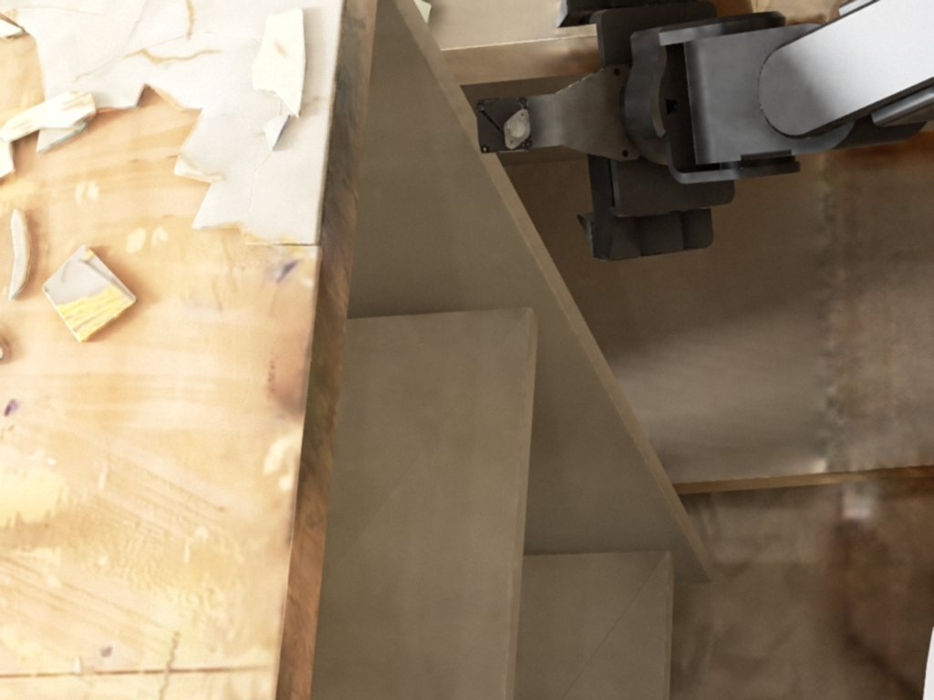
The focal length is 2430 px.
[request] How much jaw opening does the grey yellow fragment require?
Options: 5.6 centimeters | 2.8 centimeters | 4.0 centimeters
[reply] 2.8 centimeters
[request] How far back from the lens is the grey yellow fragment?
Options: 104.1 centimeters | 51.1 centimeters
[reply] 104.1 centimeters
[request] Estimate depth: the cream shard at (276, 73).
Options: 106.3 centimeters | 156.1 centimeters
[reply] 106.3 centimeters
